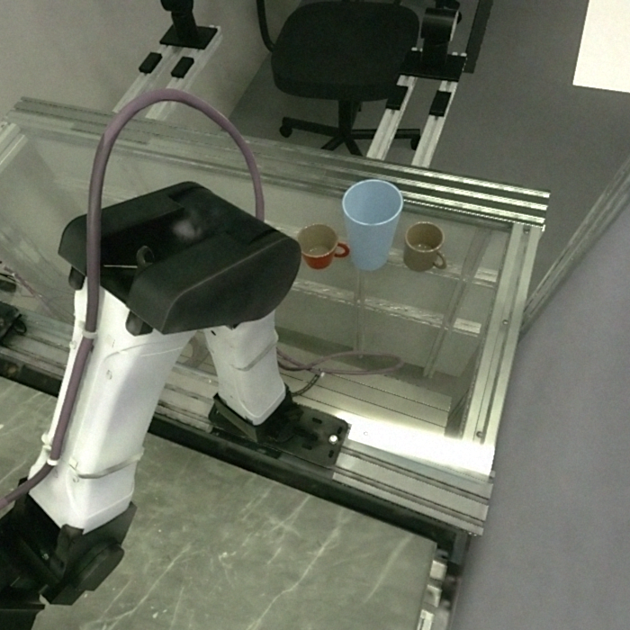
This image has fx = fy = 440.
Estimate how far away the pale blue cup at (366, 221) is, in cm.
68.7
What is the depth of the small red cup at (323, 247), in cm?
74.7
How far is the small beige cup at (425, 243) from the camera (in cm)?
70.9
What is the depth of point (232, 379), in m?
0.421
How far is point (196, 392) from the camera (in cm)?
69.6
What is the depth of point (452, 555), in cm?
57.7
